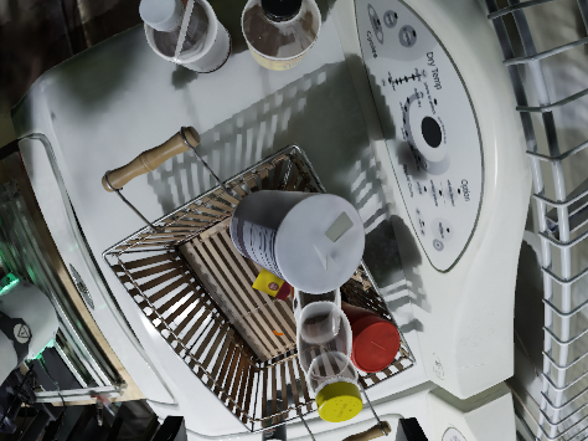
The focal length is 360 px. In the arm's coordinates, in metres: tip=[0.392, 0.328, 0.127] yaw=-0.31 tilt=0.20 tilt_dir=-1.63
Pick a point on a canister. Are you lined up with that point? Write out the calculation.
Canister: at (325, 235)
Where the gripper would land: (284, 273)
Error right in the picture ≈ 0.034 m
Error up in the picture ≈ 0.024 m
Picture right, in the arm's axes = (cos(yaw), sin(yaw)) = (cos(-0.31), sin(-0.31)) = (0.952, -0.305)
Picture up, in the arm's axes = (-sin(yaw), cos(yaw)) = (0.305, 0.952)
Move = error right * picture right + error up * picture up = 0.034 * (0.952, -0.305) + 0.024 * (0.305, 0.952) = (0.040, 0.012) m
Target = tip + move = (0.392, 0.328) + (0.040, 0.012) = (0.432, 0.340) m
Length of the move = sqrt(0.040^2 + 0.012^2) = 0.042 m
Lined up (within 0.02 m)? 0.042 >= 0.02, so no
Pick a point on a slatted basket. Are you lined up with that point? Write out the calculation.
Slatted basket: at (220, 277)
Where the gripper would land: (284, 273)
Error right in the picture ≈ -0.085 m
Error up in the picture ≈ -0.095 m
Picture right, in the arm's axes = (cos(yaw), sin(yaw)) = (cos(-0.31), sin(-0.31)) = (0.952, -0.305)
Picture up, in the arm's axes = (-sin(yaw), cos(yaw)) = (0.305, 0.952)
Move = error right * picture right + error up * picture up = -0.085 * (0.952, -0.305) + (-0.095) * (0.305, 0.952) = (-0.110, -0.065) m
Target = tip + move = (0.392, 0.328) + (-0.110, -0.065) = (0.282, 0.263) m
Length of the move = sqrt((-0.110)^2 + (-0.065)^2) = 0.128 m
Lined up (within 0.02 m)? 0.128 >= 0.02, so no
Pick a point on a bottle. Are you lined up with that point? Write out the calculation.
Bottle: at (284, 52)
Where the gripper would land: (284, 273)
Error right in the picture ≈ 0.002 m
Error up in the picture ≈ 0.173 m
Picture right, in the arm's axes = (cos(yaw), sin(yaw)) = (cos(-0.31), sin(-0.31)) = (0.952, -0.305)
Picture up, in the arm's axes = (-sin(yaw), cos(yaw)) = (0.305, 0.952)
Move = error right * picture right + error up * picture up = 0.002 * (0.952, -0.305) + 0.173 * (0.305, 0.952) = (0.055, 0.164) m
Target = tip + move = (0.392, 0.328) + (0.055, 0.164) = (0.447, 0.492) m
Length of the move = sqrt(0.055^2 + 0.164^2) = 0.173 m
Lined up (within 0.02 m)? 0.173 >= 0.02, so no
